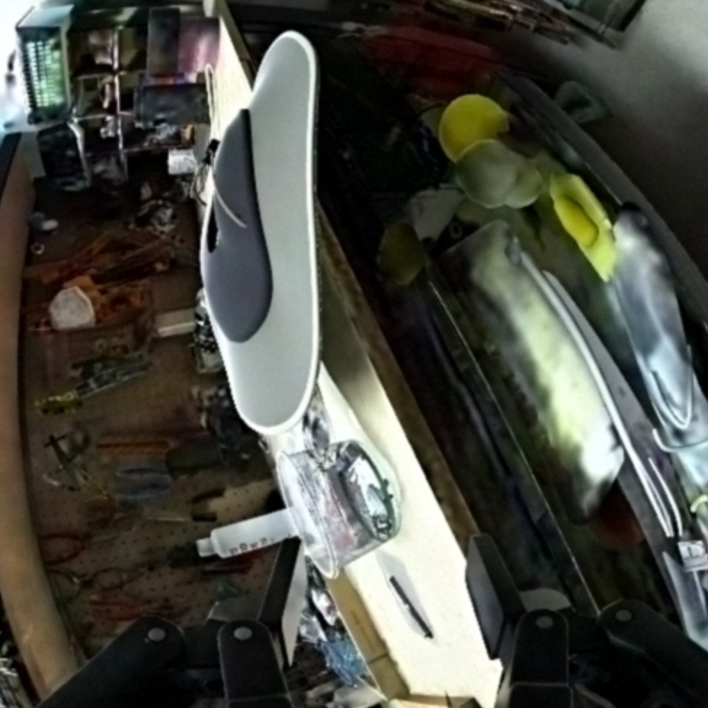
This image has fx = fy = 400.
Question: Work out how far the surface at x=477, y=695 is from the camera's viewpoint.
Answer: 27.0 cm

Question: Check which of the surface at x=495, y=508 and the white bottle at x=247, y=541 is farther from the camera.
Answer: The white bottle at x=247, y=541

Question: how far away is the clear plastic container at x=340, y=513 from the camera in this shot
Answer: 27.7 cm

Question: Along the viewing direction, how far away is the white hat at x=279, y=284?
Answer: 26.1 cm

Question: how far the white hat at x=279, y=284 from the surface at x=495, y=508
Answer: 22.1 cm

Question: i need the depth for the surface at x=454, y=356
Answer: 32.0 cm

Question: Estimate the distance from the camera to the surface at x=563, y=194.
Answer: 26.9 cm

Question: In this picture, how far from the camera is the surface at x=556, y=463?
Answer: 28.7 cm

